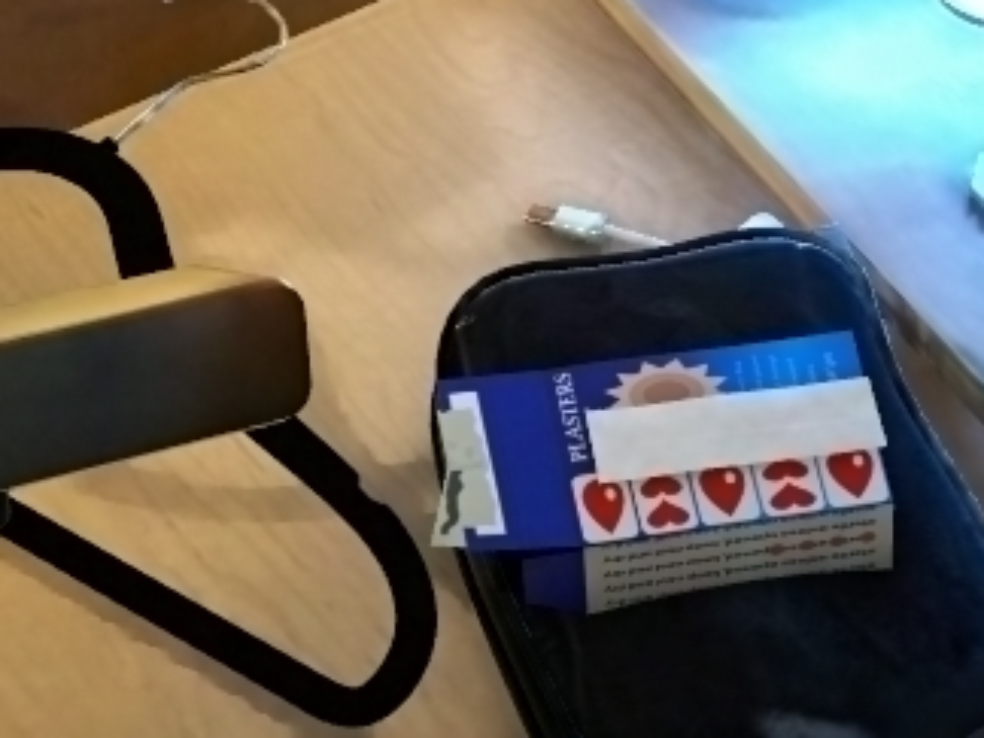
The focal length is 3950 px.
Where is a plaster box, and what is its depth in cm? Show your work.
Location: (493, 457)
Endpoints: (440, 505), (880, 451)
Apparent size = √((880 - 440)² + (505 - 451)²) = 443 px
Physical size ≈ 13.7 cm
Depth = focal length × physical size / apparent size = 3950 × 13.7 / 443 = 122.2 cm
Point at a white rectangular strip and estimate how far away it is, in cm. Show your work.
Location: (809, 414)
Endpoints: (592, 447), (876, 412)
Apparent size = √((876 - 592)² + (447 - 412)²) = 286 px
Physical size ≈ 9.0 cm
Depth = focal length × physical size / apparent size = 3950 × 9.0 / 286 = 124.3 cm
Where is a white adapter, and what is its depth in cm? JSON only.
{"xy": [557, 220], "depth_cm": 142.0}
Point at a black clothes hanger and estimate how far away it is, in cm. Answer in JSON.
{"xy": [362, 508], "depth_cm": 118.2}
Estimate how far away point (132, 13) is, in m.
1.79
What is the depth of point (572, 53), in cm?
149.5
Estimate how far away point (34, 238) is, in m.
1.44
